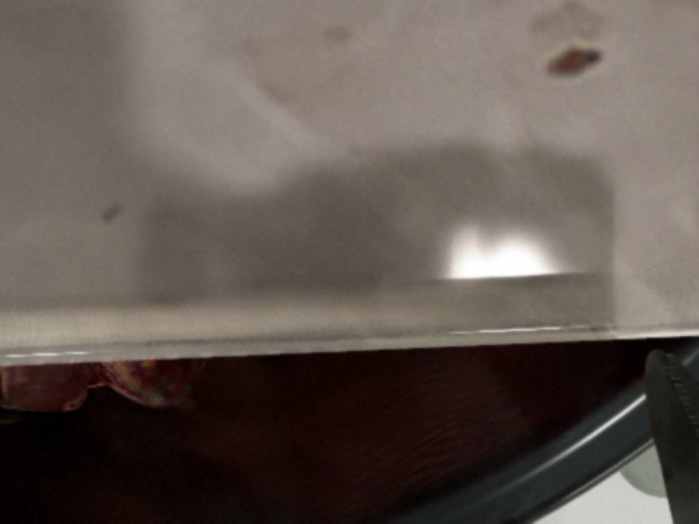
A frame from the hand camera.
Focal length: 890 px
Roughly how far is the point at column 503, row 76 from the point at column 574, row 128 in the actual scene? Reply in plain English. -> 16mm or so.
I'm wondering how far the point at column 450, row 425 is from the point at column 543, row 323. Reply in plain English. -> It comes to 52mm.
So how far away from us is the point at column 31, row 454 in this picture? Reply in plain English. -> That's 236mm.
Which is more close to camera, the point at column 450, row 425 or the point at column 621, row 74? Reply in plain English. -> Closer: the point at column 621, row 74
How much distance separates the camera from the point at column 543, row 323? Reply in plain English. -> 161mm.
